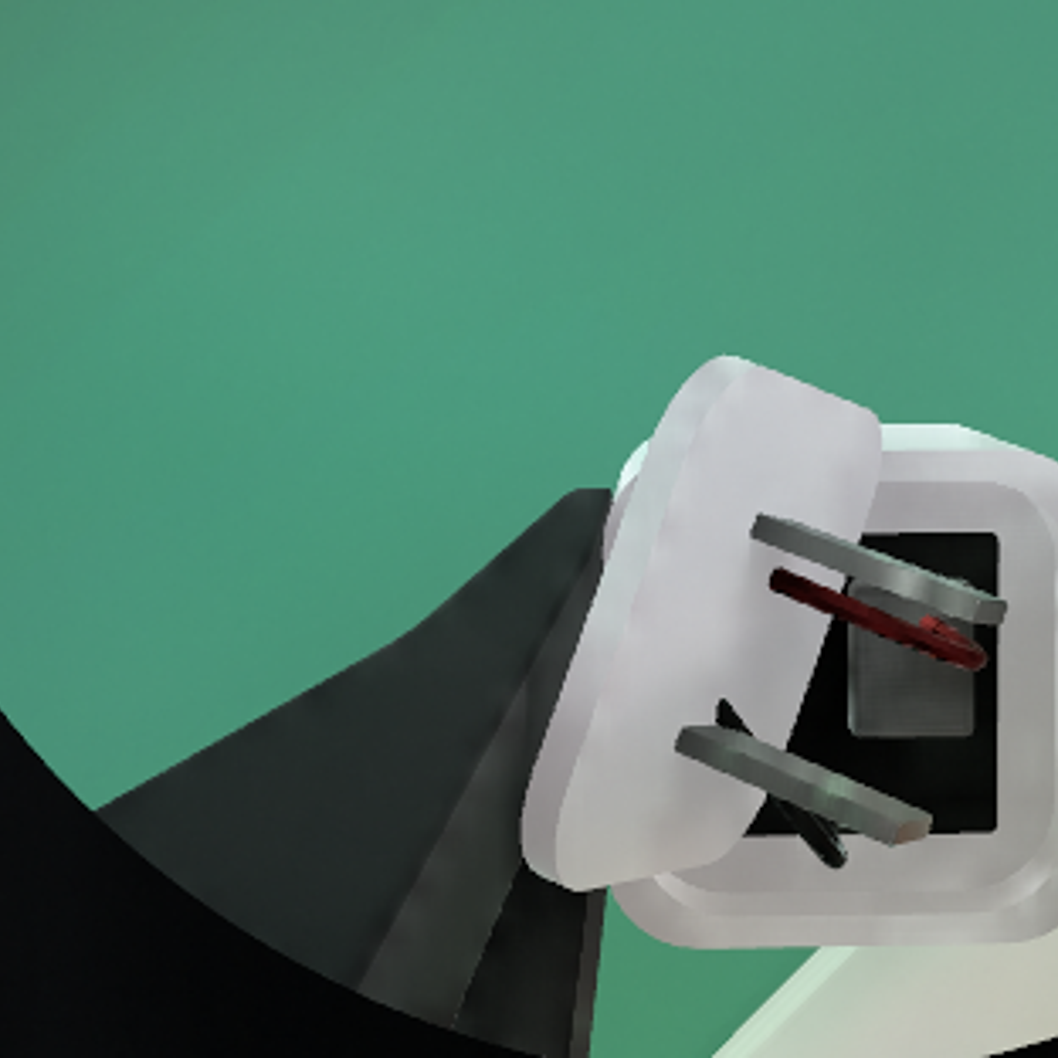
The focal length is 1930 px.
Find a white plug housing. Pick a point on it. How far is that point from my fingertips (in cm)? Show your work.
Where the fingertips would meet: pixel (839, 564), depth ≈ 13.7 cm
White plug housing: pixel (883, 700), depth ≈ 12.4 cm
Ahead = object depth − fingertip depth = 12.4 − 13.7 = -1.3 cm
Right of the fingertips ≈ 0.2 cm
Down from the fingertips ≈ 0.8 cm
Total distance = √(ahead² + right² + down²) = √((-1.3)² + 0.2² + 0.8²) = 1.5 cm
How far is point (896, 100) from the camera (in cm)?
18.6
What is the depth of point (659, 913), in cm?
12.2
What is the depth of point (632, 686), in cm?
9.5
